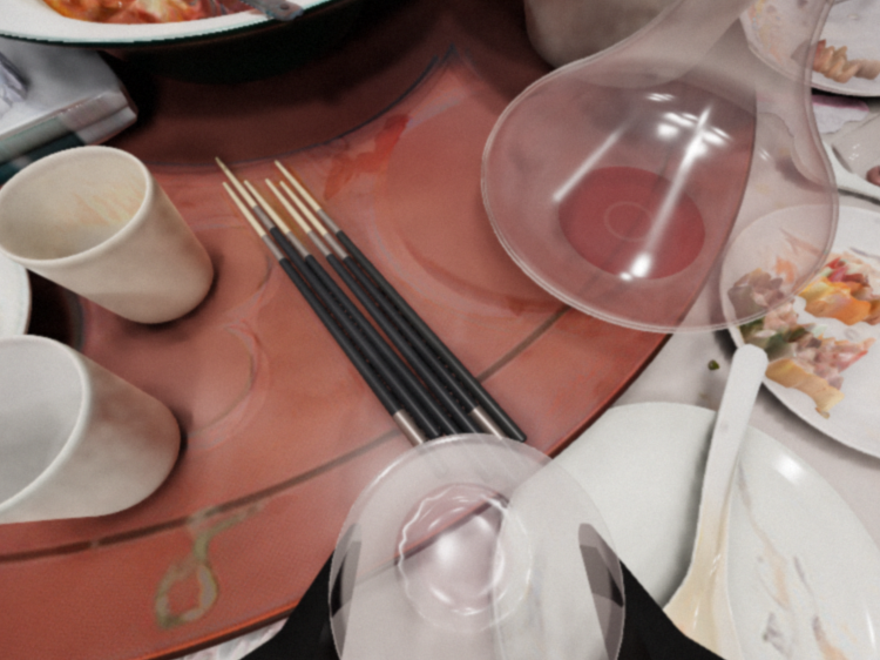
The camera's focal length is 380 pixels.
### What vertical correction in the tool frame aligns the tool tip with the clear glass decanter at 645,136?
up 0.090 m

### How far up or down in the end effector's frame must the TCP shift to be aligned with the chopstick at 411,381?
down 0.026 m

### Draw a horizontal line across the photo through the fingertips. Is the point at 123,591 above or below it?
below

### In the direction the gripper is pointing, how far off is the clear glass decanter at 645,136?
around 0.132 m

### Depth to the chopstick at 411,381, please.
around 0.212 m

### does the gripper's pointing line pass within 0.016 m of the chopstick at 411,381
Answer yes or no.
no

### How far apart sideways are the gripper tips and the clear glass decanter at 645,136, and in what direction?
right 0.081 m

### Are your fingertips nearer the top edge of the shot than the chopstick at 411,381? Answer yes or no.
no

